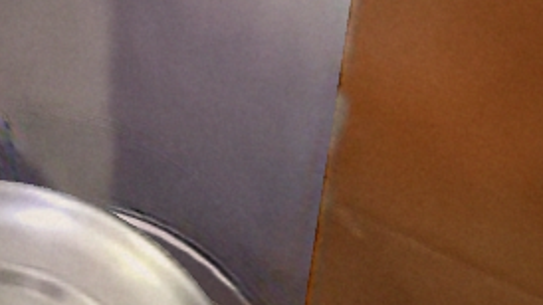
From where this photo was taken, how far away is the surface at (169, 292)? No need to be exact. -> 22 inches
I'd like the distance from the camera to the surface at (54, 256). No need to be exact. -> 23 inches
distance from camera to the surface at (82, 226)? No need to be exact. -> 23 inches
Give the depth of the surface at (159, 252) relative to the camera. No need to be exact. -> 23 inches
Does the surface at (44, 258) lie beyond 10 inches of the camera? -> yes
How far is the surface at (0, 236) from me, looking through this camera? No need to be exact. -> 23 inches
